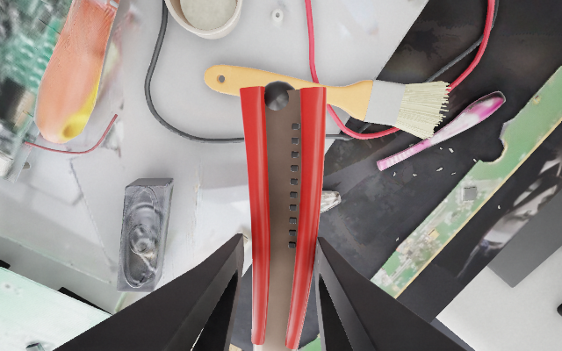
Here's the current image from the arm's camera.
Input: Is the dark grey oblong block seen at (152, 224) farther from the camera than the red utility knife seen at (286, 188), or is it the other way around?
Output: the dark grey oblong block
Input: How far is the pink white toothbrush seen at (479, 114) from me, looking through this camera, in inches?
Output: roughly 8.5 in
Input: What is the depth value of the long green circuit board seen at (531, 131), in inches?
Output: roughly 8.9 in
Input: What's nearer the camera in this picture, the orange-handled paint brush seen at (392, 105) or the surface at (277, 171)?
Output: the surface at (277, 171)
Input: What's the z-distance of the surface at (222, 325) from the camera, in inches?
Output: roughly 3.5 in
